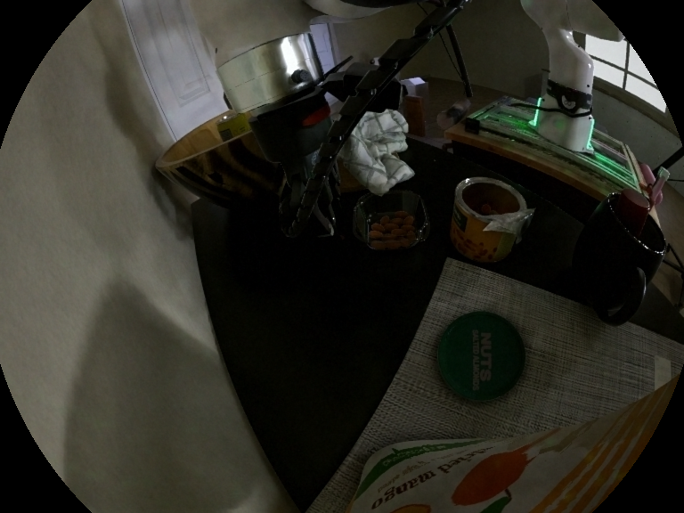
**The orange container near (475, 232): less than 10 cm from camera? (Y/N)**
N

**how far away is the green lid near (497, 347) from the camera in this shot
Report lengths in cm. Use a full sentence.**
The camera depth at the green lid near (497, 347) is 18.0 cm.

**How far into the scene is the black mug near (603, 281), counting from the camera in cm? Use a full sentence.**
By my estimate, the black mug near (603, 281) is 14.1 cm from the camera.

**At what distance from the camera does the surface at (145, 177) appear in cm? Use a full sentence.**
The camera depth at the surface at (145, 177) is 26.6 cm.

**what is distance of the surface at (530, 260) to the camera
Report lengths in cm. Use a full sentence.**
By my estimate, the surface at (530, 260) is 23.9 cm from the camera.

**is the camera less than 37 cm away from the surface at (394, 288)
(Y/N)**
Y

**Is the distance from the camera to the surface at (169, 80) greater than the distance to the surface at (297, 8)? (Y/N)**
Y

